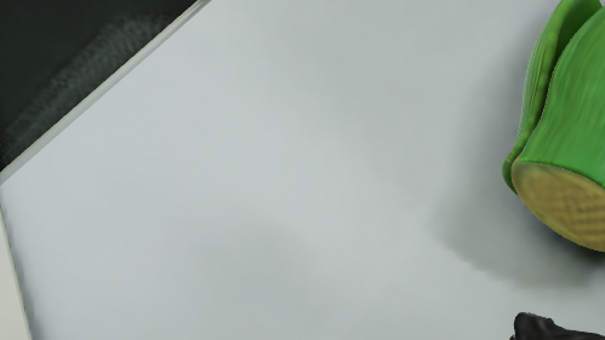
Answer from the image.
which is deeper the surface at 598,29 or the surface at 216,0
Answer in a sentence.

That would be the surface at 216,0.

What's the camera's distance to the surface at 336,333? Roughly is fine. Tell me briefly.

About 9 inches from the camera.

Where along the depth axis is the surface at 468,75, counting from the camera? Roughly is fine. Answer in a sentence.

It's roughly 10 inches from the lens.

Would you say the surface at 218,61 or the surface at 569,195 is farther from the camera? Answer in a sentence.

I'd go with the surface at 218,61.

What's the spatial distance between the surface at 468,75 and the surface at 336,333? Roughly is fine. Answer in a sentence.

The distance is about 3 inches.

What distance separates the surface at 302,218 from the camera? Roughly is fine. Tell me briefly.

10 inches or so.

What's the 3D distance the surface at 598,29 to the surface at 218,61? Roughly is fine. Answer in a sentence.

My estimate is 4 inches.

how far the surface at 302,218 from the surface at 569,195
Roughly is fine. Tell me briefly.

Looks like 2 inches.

